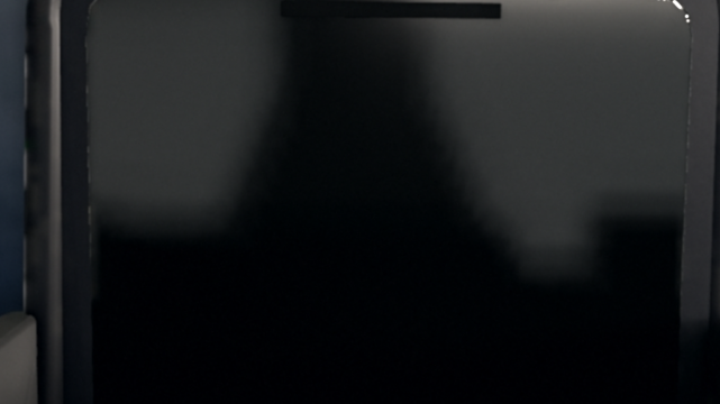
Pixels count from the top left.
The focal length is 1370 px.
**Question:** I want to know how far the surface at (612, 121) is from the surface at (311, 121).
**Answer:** That's roughly 2.3cm.

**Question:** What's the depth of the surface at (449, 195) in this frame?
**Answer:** It's about 10.4cm away.

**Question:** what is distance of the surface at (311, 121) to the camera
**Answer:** Close to 10.4cm.

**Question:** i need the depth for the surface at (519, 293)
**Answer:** Close to 10.5cm.

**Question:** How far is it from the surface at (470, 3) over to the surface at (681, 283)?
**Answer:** Just about 2.7cm.

